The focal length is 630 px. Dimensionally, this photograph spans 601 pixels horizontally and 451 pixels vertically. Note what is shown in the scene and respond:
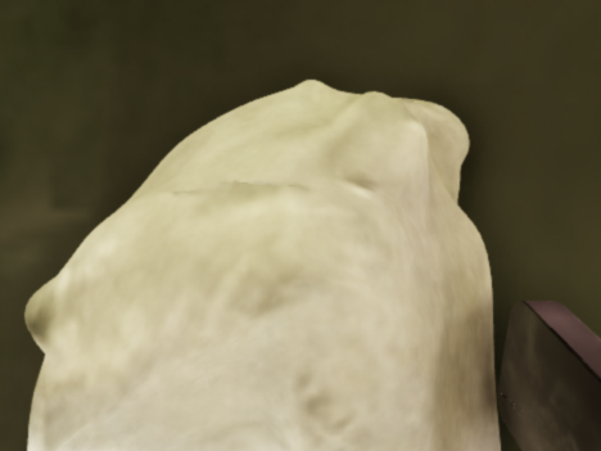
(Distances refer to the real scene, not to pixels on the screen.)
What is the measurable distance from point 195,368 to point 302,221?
2.6cm

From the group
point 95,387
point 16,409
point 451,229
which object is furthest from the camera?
point 16,409

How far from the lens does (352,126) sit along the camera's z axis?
3.72 inches

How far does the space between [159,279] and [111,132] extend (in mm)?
80

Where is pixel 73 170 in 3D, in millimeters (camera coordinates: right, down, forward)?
(-57, -14, 155)

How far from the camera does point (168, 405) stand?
9.0 centimetres

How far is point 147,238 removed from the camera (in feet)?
0.302

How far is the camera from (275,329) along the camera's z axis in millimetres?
87

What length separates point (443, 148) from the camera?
13.2 centimetres

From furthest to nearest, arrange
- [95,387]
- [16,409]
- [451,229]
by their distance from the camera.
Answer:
1. [16,409]
2. [451,229]
3. [95,387]

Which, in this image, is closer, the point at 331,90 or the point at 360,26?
the point at 331,90

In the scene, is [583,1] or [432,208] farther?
[583,1]

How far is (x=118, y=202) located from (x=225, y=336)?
0.078m

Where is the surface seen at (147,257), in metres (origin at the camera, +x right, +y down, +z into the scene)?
(-0.022, 0.005, 0.090)

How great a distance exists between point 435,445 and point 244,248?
0.124 feet

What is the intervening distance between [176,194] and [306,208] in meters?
0.021

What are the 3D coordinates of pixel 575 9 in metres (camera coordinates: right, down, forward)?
(0.062, -0.049, 0.156)

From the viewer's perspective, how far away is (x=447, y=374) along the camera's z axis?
9.4cm

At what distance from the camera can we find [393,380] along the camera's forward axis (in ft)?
0.273

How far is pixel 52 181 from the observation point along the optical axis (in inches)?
6.09

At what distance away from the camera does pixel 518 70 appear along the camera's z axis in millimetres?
153
